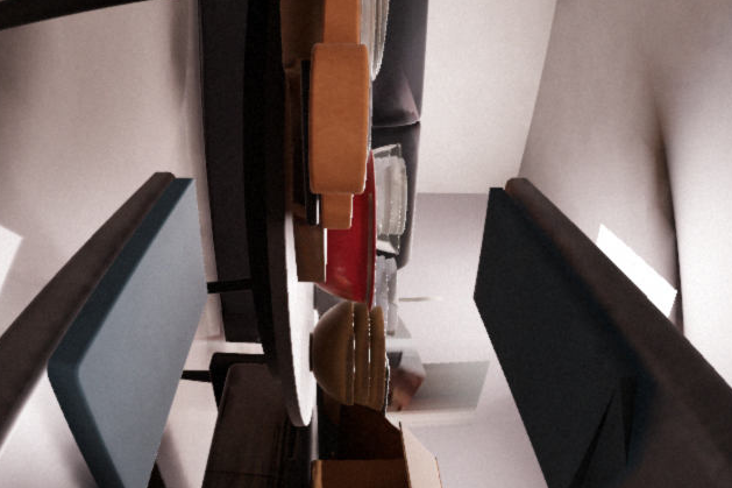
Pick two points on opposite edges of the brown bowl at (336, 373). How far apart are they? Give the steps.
Real size ≈ 10.7 cm
Opposite edges: (331, 308), (331, 397)
Size in pixels = 397 - 308 = 89 px
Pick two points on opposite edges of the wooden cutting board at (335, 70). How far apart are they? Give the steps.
Real size ≈ 1.5 cm
Opposite edges: (311, 70), (368, 70)
Size in pixels = 368 - 311 = 57 px
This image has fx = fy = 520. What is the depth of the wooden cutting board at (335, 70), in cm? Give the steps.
Depth = focal length · real size / size in pixels = 520 · 1.5 / 57 = 13.7 cm
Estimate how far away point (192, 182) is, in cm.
7.2
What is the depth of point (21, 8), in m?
0.294
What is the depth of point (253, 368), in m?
1.196
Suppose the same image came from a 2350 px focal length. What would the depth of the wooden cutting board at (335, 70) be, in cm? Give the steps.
Depth = focal length · real size / size in pixels = 2350 · 1.5 / 57 = 61.8 cm
